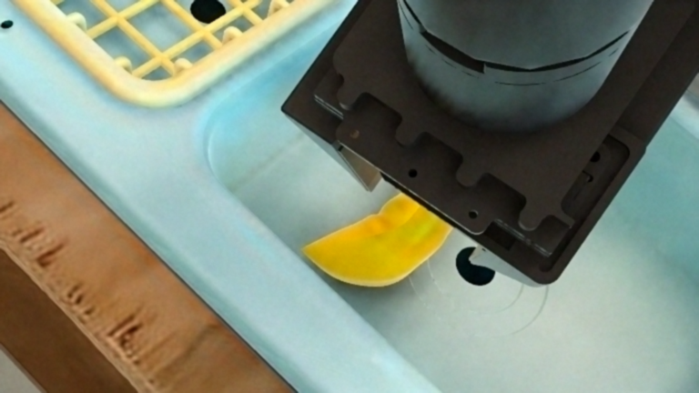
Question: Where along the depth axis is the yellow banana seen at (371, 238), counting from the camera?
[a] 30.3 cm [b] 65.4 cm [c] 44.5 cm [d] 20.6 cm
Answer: [a]

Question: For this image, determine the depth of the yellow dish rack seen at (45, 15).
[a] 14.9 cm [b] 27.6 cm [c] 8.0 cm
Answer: [b]

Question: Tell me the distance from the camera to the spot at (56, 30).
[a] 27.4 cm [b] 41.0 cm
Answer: [a]

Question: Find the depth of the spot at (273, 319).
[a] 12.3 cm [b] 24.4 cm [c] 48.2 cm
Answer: [b]

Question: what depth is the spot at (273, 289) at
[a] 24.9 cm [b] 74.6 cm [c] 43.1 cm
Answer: [a]

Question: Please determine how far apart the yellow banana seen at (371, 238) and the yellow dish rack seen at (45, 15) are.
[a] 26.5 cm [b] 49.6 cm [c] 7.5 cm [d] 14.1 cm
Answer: [d]

